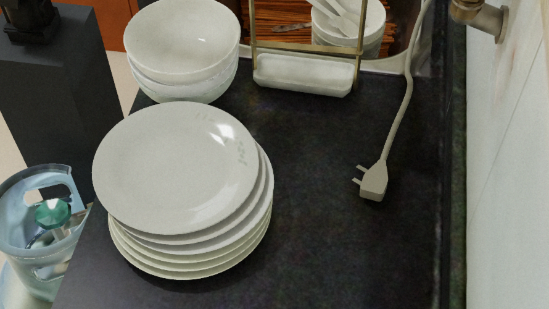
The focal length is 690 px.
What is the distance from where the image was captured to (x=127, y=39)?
36.44 inches

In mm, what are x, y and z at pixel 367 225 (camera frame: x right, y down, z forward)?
(114, 87, 851)

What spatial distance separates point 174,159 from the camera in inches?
33.63

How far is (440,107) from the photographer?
0.970 m

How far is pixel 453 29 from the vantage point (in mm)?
990

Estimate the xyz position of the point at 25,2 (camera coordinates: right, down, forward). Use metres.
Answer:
(-0.361, -0.221, 1.008)

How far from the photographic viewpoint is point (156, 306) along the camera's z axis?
788 millimetres

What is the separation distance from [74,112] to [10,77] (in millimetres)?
110

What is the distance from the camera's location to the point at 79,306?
789 mm

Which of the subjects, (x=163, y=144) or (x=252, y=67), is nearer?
(x=163, y=144)

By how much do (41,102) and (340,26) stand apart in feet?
1.619

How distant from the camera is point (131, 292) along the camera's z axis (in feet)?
2.623

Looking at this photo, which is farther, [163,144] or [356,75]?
[356,75]

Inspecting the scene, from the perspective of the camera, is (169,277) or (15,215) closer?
(169,277)

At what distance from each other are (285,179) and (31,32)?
1.516ft

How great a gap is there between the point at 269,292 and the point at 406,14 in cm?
64.8

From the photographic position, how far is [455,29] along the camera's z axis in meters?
0.986
